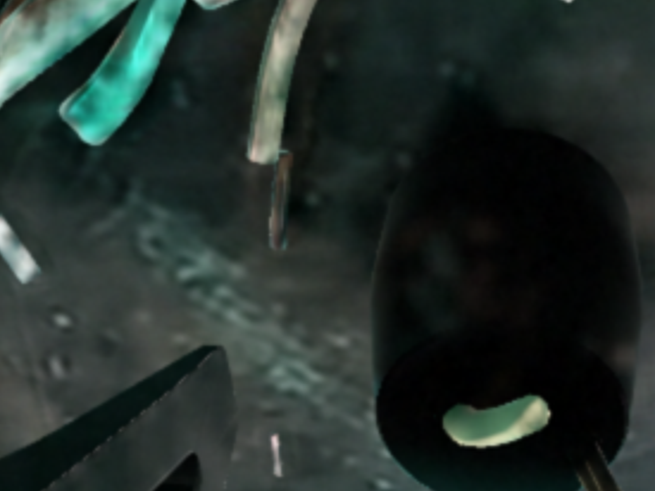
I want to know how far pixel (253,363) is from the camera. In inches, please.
roughly 6.6 in
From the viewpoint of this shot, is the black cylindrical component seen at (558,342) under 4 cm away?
no
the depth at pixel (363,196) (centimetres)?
roughly 14.2 cm
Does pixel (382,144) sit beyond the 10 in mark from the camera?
no
